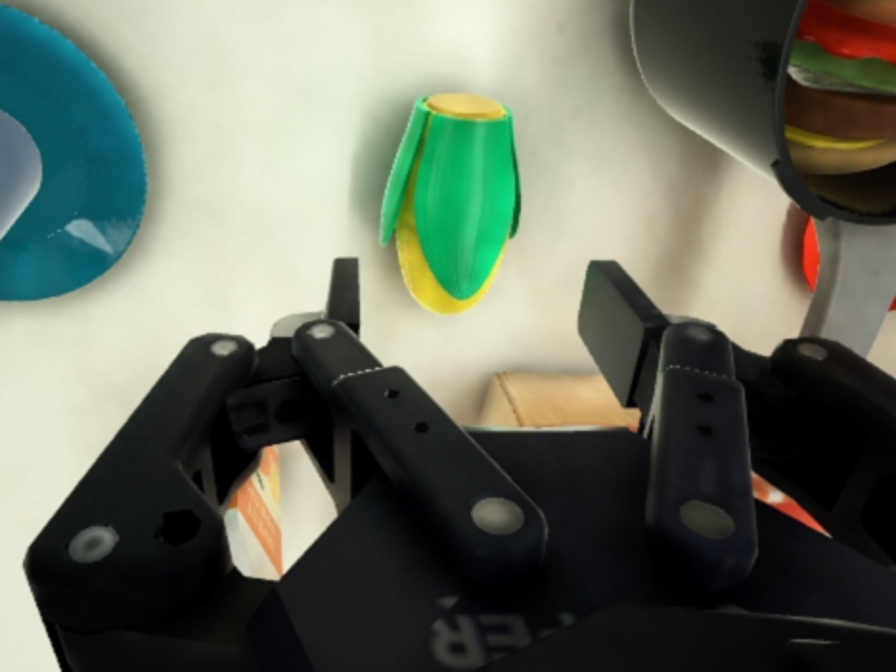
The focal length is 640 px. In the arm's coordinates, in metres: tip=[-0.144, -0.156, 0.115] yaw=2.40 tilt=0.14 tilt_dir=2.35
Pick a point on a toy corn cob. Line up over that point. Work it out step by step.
Toy corn cob: at (441, 167)
Where the gripper would land: (436, 236)
Offset right in the picture ~ 0.001 m
Offset up in the picture ~ 0.021 m
Picture right, in the arm's axes = (cos(yaw), sin(yaw)) = (cos(2.40), sin(2.40)) = (-0.737, 0.675)
Picture up, in the arm's axes = (-sin(yaw), cos(yaw)) = (-0.675, -0.737)
Move = offset right * picture right + offset up * picture up = 0.001 * (-0.737, 0.675) + 0.021 * (-0.675, -0.737) = (-0.015, -0.015) m
Goal = tip + move = (-0.144, -0.156) + (-0.015, -0.015) = (-0.159, -0.171) m
Length of the move = sqrt((-0.015)**2 + (-0.015)**2) = 0.021 m
Lined up already (within 0.02 m)? 0.021 >= 0.02, so no
